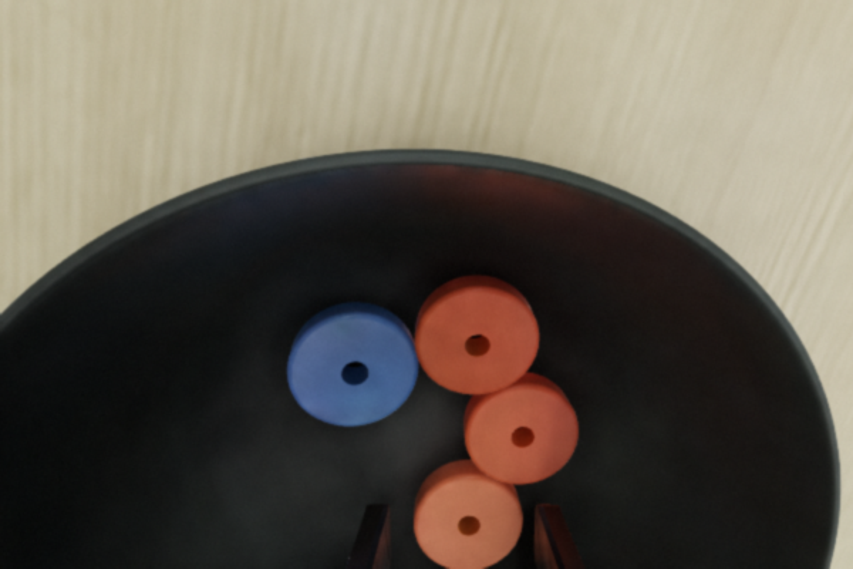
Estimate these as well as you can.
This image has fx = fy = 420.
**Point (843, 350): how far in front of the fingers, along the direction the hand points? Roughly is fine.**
3 cm.

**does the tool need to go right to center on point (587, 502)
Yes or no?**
Yes.

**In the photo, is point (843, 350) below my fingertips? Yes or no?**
No.

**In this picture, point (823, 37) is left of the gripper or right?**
Right.

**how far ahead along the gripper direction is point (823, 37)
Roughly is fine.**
1 cm.

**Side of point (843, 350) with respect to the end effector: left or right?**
Right.

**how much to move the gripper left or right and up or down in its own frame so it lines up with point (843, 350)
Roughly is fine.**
14 cm to the right / 5 cm up.

